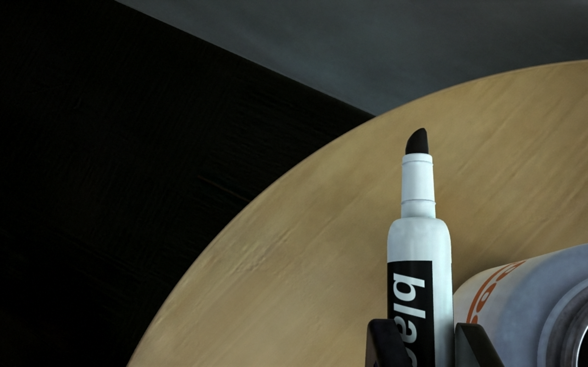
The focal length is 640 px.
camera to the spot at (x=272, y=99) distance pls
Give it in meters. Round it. 1.17 m
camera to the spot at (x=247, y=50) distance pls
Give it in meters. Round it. 1.13 m
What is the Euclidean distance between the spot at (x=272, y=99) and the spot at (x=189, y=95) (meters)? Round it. 0.16 m
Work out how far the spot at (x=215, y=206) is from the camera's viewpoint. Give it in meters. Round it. 1.15 m
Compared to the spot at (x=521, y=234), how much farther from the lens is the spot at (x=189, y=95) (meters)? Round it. 0.76 m
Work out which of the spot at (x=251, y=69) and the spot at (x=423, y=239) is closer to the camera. the spot at (x=423, y=239)
